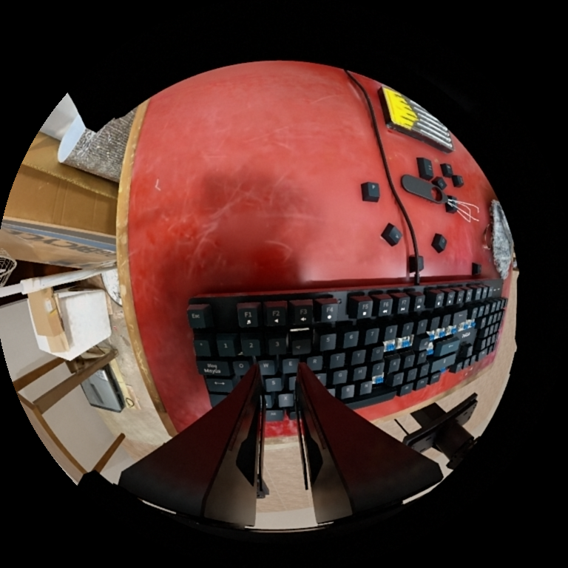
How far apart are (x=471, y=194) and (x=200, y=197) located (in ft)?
1.19

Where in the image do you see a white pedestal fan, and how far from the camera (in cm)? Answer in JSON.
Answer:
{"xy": [106, 269], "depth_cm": 66.4}

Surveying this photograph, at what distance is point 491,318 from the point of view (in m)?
0.17

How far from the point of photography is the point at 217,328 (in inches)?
6.07

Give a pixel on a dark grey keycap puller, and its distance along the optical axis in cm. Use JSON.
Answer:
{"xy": [425, 188], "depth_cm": 16.7}

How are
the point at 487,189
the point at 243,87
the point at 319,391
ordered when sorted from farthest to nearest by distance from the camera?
the point at 487,189, the point at 243,87, the point at 319,391

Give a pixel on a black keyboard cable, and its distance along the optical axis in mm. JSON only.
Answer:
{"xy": [417, 273], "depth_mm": 170}

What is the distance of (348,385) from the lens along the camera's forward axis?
16.1 centimetres

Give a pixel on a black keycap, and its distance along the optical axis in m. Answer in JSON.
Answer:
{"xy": [366, 188], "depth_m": 0.163}

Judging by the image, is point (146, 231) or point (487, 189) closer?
point (146, 231)

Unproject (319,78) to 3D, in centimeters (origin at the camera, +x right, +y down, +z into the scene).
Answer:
(4.2, -24.8, 14.5)

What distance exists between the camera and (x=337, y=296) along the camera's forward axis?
158 mm

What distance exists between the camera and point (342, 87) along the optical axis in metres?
0.15

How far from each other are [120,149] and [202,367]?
40.0 centimetres

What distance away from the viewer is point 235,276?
0.17m

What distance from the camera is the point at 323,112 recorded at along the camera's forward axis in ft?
0.51

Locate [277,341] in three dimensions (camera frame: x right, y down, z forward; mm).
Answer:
(-5, 42, 142)

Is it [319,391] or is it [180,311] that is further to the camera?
[180,311]

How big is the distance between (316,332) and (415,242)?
0.13 m

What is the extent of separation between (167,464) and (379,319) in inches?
7.11

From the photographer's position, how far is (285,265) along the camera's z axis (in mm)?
175
